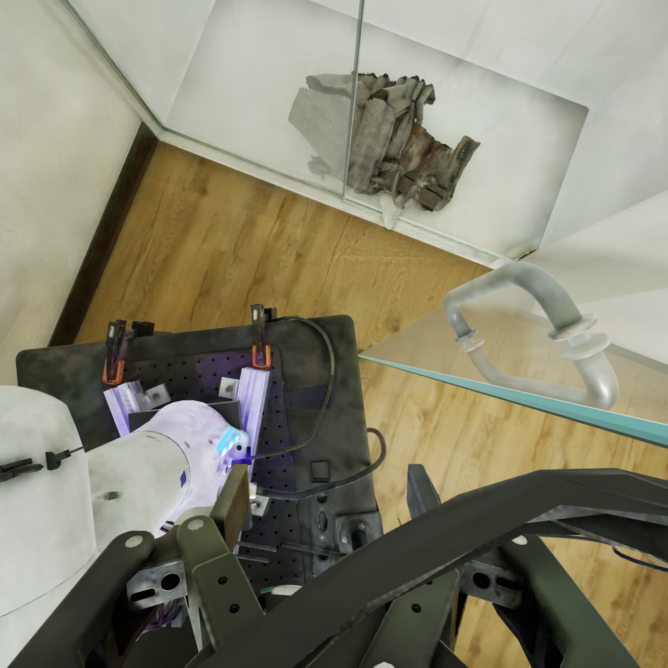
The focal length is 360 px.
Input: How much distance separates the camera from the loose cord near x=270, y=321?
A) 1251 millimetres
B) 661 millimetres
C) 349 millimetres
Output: B
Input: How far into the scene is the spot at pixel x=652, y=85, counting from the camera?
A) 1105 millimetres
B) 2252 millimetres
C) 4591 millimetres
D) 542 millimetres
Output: A
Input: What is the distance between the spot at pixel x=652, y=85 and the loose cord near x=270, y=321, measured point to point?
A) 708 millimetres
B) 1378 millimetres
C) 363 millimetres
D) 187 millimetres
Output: B
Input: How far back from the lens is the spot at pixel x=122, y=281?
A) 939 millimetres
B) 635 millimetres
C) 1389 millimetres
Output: C
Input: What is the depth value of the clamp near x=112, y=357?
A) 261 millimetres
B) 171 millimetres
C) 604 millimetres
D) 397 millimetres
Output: C
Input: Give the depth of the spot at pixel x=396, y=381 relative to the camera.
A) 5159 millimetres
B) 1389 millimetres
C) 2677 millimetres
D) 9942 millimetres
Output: B
